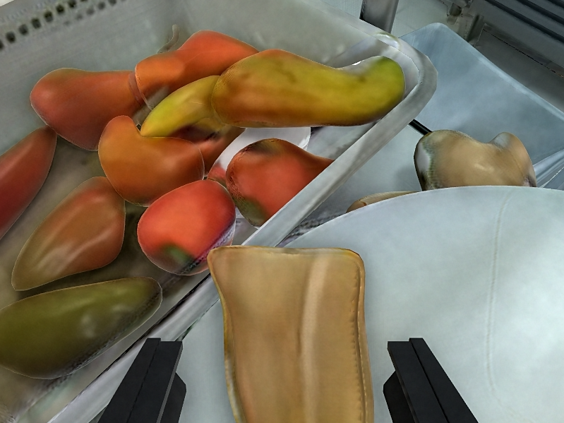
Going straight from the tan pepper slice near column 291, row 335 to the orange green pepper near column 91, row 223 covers 7.6 in.
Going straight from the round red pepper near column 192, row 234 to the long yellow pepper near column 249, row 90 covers 3.9 in.
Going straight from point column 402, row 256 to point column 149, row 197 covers 7.5 in.
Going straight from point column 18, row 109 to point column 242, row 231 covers 8.2 in.
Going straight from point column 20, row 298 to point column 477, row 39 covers 71.1 in.
